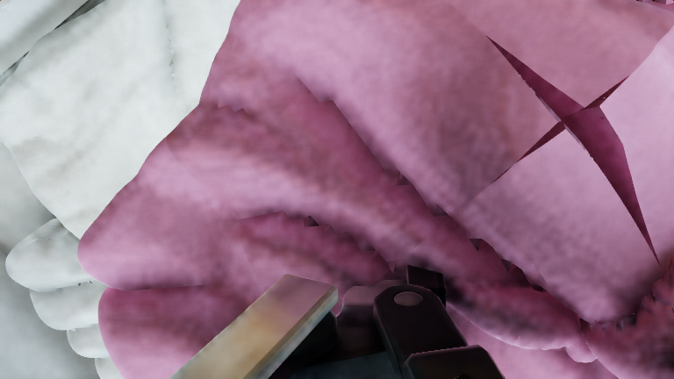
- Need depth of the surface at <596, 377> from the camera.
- 13.7 cm
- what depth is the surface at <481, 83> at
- 12.4 cm
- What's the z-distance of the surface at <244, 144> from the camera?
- 15.4 cm
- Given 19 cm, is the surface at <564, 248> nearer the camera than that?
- Yes
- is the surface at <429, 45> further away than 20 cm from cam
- No
